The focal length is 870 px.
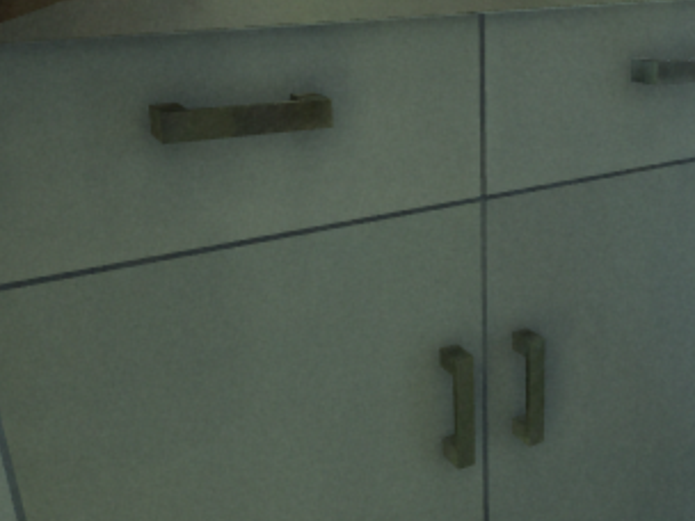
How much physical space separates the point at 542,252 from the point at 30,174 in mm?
371

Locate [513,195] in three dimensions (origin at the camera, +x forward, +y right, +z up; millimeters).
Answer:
(649, 126, 49)

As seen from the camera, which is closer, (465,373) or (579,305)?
(465,373)

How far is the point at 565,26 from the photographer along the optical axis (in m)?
0.62

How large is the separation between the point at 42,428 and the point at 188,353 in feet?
0.32

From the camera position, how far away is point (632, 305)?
0.73 meters

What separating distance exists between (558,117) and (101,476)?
0.41 metres

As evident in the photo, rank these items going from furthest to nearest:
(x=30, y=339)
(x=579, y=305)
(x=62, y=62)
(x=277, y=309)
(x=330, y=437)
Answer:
(x=579, y=305) > (x=330, y=437) > (x=277, y=309) > (x=30, y=339) > (x=62, y=62)

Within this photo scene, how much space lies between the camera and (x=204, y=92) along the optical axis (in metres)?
0.54

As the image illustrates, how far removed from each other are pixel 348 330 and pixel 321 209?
0.09 m

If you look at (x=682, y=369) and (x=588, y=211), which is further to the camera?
(x=682, y=369)

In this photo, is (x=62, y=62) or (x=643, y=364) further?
(x=643, y=364)

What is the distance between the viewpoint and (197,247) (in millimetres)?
561

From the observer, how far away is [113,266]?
0.55 meters

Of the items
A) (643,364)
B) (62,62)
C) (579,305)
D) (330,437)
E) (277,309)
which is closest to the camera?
(62,62)

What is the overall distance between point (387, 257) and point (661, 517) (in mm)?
449

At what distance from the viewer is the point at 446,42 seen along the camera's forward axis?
0.59 meters

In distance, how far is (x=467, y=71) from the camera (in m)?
0.60

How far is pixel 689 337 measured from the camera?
0.78 metres

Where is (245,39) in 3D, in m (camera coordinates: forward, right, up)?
(0.536, -0.059, 0.132)

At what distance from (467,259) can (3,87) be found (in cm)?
32.6

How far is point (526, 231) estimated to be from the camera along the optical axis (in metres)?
0.66

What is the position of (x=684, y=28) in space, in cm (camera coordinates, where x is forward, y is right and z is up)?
(67.1, 26.9, 18.6)
